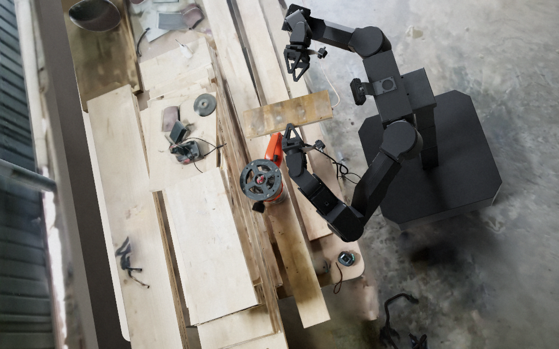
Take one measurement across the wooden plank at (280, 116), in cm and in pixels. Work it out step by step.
Actual span ≈ 31.3 cm
Edge pixels: (244, 125), (330, 104)
Apparent span = √((330 − 244)² + (125 − 104)²) = 89 px
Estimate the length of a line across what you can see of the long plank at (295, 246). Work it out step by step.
Actual span ≈ 11.1 cm
Edge pixels: (280, 251), (305, 243)
Apparent span = √((305 − 280)² + (251 − 243)²) = 26 px
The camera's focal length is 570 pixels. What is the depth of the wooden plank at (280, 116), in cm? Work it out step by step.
Depth = focal length × actual span ÷ apparent span = 570 × 31.3 ÷ 89 = 200.5 cm
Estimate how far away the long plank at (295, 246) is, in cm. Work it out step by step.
Depth = focal length × actual span ÷ apparent span = 570 × 11.1 ÷ 26 = 243.3 cm
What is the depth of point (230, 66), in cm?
262.2
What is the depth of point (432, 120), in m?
2.291
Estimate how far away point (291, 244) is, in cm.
232.8
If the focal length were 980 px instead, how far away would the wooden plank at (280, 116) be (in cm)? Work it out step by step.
Depth = focal length × actual span ÷ apparent span = 980 × 31.3 ÷ 89 = 344.7 cm
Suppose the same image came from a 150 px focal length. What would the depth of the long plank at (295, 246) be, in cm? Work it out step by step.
Depth = focal length × actual span ÷ apparent span = 150 × 11.1 ÷ 26 = 64.0 cm
